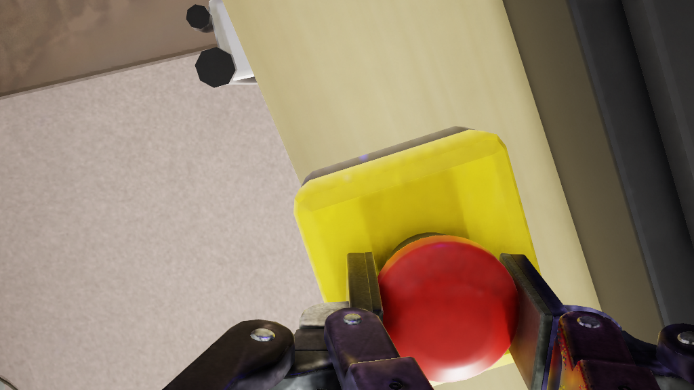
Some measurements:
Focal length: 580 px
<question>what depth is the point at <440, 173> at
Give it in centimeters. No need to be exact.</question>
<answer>17 centimeters</answer>
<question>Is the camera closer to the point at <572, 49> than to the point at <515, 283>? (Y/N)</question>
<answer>N</answer>
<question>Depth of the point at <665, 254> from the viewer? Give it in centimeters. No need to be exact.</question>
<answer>26 centimeters</answer>
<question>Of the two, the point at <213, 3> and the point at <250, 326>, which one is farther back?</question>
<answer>the point at <213, 3></answer>
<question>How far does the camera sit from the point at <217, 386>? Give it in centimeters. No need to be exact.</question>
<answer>10 centimeters</answer>
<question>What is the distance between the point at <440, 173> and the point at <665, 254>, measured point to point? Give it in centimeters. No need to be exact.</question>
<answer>15 centimeters</answer>
